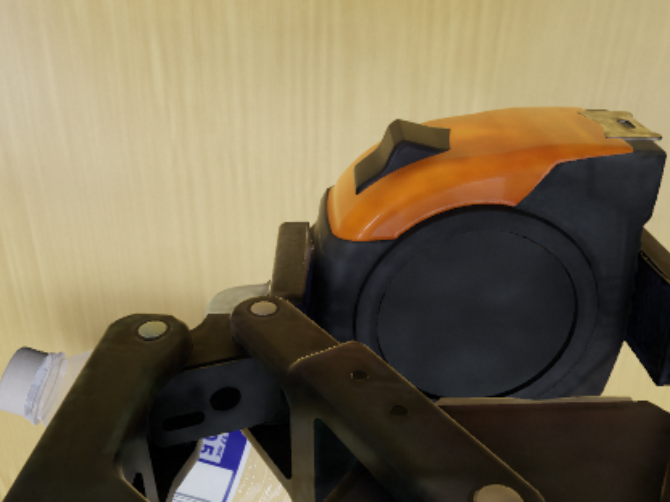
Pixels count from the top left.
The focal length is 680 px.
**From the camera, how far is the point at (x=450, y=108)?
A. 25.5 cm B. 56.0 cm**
A

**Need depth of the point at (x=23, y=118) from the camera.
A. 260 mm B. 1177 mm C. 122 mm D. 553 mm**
A

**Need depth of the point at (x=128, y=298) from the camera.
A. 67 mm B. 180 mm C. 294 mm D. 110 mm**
C

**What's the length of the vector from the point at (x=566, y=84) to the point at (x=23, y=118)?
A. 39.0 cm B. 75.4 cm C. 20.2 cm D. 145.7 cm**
C

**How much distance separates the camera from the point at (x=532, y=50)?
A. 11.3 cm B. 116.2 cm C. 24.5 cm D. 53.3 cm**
C

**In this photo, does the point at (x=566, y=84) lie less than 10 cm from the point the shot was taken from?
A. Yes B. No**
B

